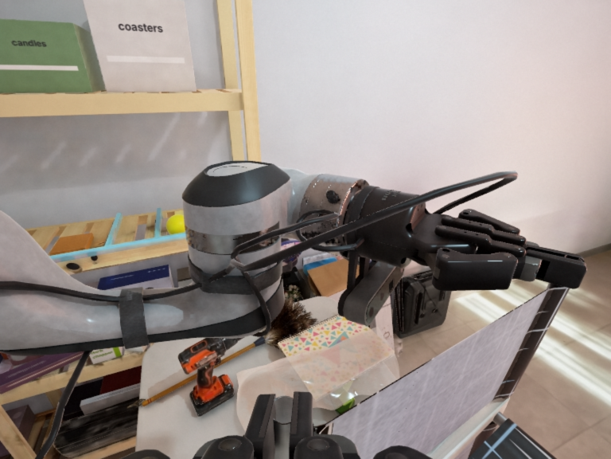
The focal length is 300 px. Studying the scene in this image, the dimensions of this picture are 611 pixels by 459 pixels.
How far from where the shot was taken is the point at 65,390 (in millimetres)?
223

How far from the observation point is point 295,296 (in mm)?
1520

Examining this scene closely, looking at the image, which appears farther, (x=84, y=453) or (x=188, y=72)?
(x=84, y=453)

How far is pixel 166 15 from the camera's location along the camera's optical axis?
84.6cm

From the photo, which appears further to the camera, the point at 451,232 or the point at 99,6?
the point at 99,6

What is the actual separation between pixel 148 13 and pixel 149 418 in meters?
1.126

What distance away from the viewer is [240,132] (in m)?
1.265

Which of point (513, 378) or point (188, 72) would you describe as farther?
point (188, 72)

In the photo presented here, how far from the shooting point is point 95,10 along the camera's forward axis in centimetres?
78.9

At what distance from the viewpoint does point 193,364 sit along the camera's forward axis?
78.6cm

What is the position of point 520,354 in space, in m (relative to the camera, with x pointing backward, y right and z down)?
(-0.266, 0.190, 0.110)

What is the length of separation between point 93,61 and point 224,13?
46.6cm

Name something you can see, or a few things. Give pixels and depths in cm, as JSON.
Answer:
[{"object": "patterned spiral notebook", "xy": [301, 344], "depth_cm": 99.3}, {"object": "orange cordless drill", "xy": [211, 351], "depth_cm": 80.9}]

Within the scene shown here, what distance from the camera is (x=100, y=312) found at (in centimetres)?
26.9

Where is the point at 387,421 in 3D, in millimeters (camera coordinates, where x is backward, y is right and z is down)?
(-171, 47, 109)

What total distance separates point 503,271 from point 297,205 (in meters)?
0.191

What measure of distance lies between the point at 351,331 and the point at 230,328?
0.818 meters

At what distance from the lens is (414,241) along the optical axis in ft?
0.864
